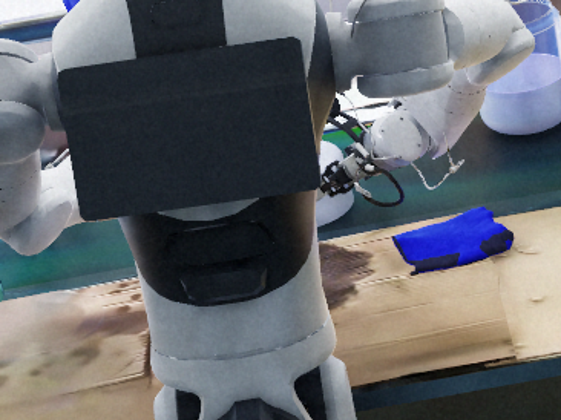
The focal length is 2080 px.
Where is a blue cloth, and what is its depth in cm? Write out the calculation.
Pixel: (449, 238)
Edge pixels: (403, 259), (504, 225)
Span in pixels = sqrt((504 - 403)**2 + (259 - 225)**2) = 107 px
Real span ~ 15.5 cm
Distance = focal length * real span / span in pixels = 2080 * 15.5 / 107 = 301.3 cm
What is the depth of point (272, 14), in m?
2.357
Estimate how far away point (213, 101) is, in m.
2.295
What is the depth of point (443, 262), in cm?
298.8
